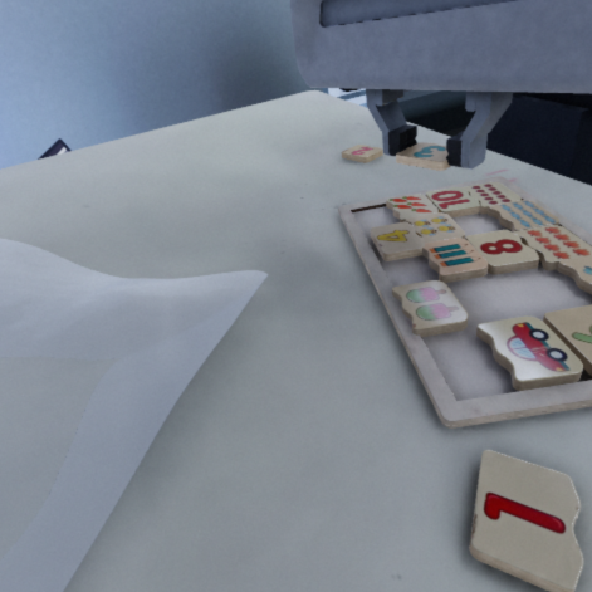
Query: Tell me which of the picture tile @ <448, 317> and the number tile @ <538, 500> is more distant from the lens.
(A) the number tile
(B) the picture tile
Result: B
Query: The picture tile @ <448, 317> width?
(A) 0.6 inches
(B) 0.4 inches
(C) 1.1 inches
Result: C
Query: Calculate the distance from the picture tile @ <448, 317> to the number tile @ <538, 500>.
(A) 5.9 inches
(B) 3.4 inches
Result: B
